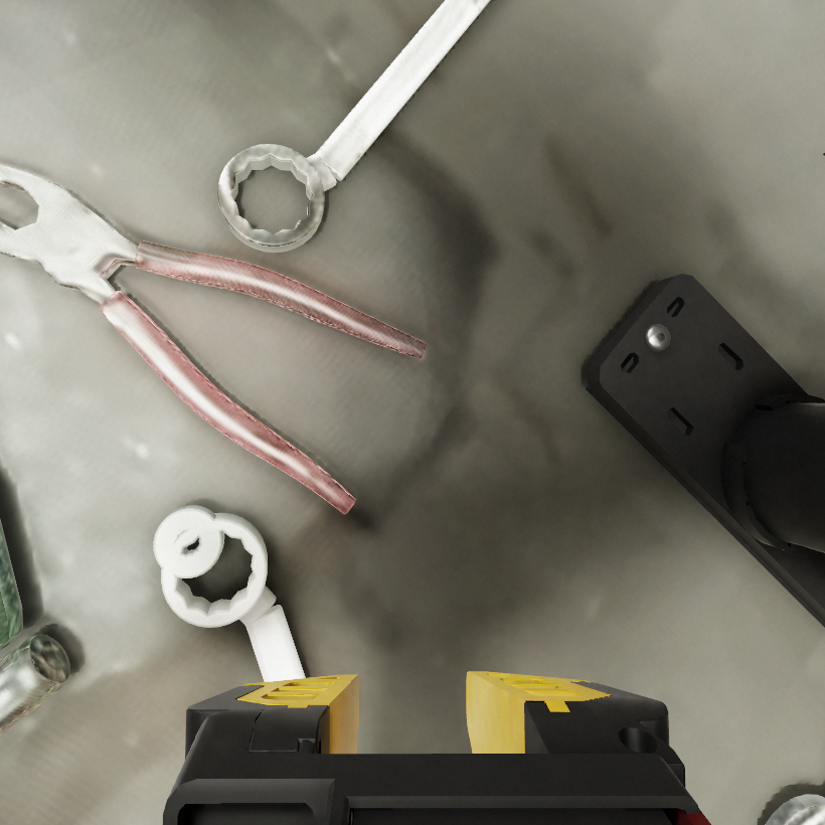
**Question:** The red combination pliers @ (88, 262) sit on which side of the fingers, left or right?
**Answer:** left

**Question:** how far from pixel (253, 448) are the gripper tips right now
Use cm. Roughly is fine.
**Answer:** 11 cm

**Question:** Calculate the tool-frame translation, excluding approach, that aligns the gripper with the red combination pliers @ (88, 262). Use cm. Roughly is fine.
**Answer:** 12 cm to the left, then 14 cm up

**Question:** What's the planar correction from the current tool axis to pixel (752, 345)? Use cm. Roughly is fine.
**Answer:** 16 cm to the right, then 11 cm up

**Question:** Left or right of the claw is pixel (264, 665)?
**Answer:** left

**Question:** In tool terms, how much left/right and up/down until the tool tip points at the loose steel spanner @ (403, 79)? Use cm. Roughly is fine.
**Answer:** 0 cm to the left, then 23 cm up

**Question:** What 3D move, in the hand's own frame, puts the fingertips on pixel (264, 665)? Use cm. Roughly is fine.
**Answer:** 6 cm to the left, then 2 cm down, then 6 cm forward

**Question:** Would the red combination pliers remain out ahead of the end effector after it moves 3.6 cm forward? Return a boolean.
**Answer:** true

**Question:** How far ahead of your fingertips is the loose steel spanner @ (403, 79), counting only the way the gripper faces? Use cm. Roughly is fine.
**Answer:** 8 cm

